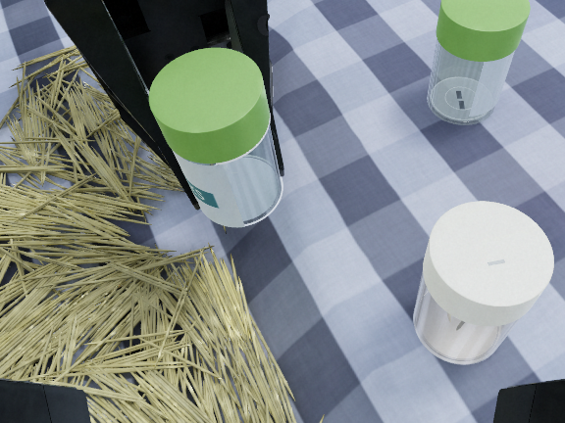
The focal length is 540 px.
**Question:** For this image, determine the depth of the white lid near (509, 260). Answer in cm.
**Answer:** 21.6

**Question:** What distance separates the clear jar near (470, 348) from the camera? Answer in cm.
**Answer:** 24.8

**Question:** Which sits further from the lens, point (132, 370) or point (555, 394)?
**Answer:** point (132, 370)

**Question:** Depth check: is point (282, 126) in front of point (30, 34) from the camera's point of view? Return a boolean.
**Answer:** True

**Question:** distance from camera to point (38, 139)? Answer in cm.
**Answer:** 42.0

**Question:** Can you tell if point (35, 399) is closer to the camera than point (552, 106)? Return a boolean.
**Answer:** True

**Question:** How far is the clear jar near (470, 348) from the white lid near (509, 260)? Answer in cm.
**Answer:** 5.4

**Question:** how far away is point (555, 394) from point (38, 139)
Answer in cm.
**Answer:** 41.4

